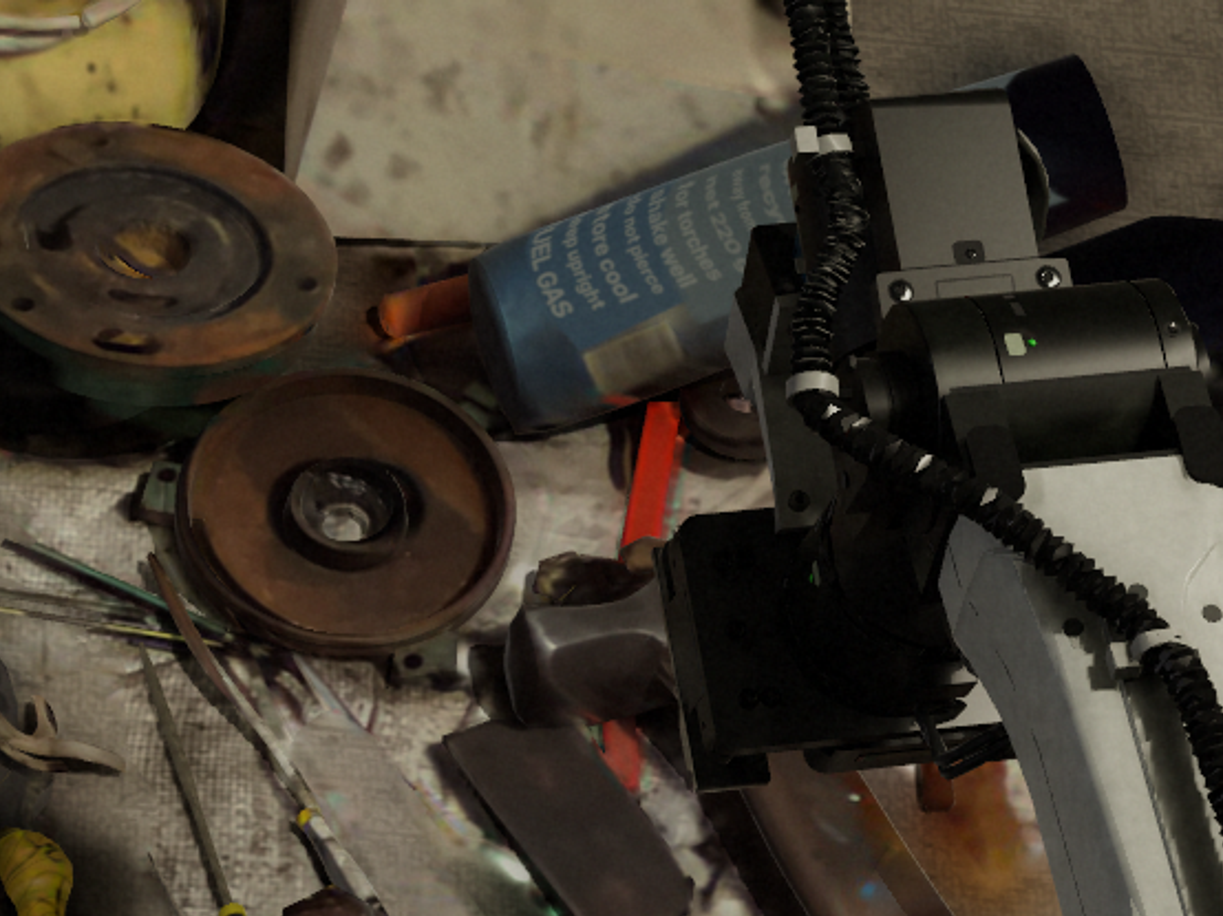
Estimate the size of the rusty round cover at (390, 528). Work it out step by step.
Real span: about 10.8 cm
Edges: (187, 454), (505, 570)
Span in pixels = sqrt((505 - 187)^2 + (570 - 454)^2) = 338 px
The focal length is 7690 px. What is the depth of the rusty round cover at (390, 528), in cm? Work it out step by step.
Distance = focal length * real span / span in pixels = 7690 * 10.8 / 338 = 245.7 cm
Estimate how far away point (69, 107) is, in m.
2.49
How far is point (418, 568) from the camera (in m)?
2.43
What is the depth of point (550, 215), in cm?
251.1
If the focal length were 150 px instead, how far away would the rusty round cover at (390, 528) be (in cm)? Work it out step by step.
Distance = focal length * real span / span in pixels = 150 * 10.8 / 338 = 4.8 cm
